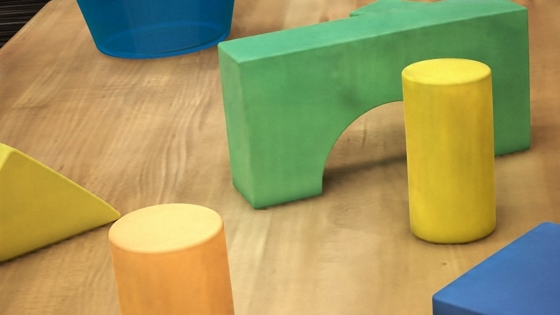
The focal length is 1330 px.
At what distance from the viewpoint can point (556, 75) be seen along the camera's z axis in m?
0.802

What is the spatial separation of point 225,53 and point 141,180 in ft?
0.321

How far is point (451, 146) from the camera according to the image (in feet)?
1.876

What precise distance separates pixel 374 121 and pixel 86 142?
166 millimetres

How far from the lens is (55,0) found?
1118mm

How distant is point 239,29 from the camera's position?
972mm

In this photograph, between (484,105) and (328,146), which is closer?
(484,105)

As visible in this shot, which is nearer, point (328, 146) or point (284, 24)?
point (328, 146)

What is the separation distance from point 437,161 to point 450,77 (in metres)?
0.037

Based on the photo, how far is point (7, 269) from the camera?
609mm

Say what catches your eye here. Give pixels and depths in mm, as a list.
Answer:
- yellow cylinder [447,203]: 582 mm

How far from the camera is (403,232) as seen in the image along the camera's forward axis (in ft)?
1.990

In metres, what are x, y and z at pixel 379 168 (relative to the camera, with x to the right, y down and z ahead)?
(0.051, 0.006, 0.685)

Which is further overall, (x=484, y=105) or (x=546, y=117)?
(x=546, y=117)

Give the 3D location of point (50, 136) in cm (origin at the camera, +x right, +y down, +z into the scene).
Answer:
(-13.5, -1.2, 78.3)

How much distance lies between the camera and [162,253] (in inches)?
16.73

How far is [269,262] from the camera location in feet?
1.936

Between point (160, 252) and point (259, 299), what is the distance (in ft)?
0.452
